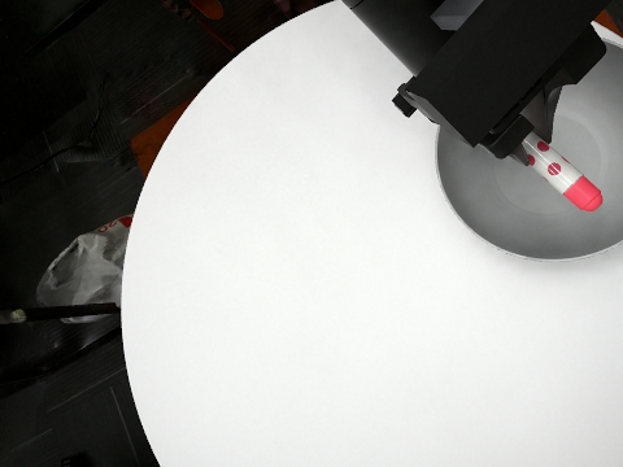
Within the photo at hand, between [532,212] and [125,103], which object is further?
[125,103]

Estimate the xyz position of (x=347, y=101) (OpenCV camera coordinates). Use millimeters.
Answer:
(35, -129, 499)

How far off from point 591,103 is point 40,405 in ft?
5.585

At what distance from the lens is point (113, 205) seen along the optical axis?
5.072 feet

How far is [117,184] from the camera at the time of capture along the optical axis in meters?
1.546

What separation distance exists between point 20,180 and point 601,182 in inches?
68.54

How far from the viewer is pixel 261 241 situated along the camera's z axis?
52.3cm

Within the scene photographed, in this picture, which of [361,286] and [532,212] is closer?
[532,212]

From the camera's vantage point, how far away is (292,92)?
1.714 ft

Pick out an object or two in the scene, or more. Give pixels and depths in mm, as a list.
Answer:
- polka dot tube [547,169]: 315 mm

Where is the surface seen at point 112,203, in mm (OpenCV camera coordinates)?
(-582, -89, 1549)

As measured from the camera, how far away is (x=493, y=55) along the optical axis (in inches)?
6.35

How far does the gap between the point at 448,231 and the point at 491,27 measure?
30.8cm

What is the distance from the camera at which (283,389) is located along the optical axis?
502 mm

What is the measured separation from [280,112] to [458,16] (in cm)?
34.8

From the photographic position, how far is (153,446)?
554 millimetres

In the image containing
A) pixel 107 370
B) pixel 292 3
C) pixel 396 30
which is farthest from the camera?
pixel 107 370

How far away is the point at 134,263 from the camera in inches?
22.90
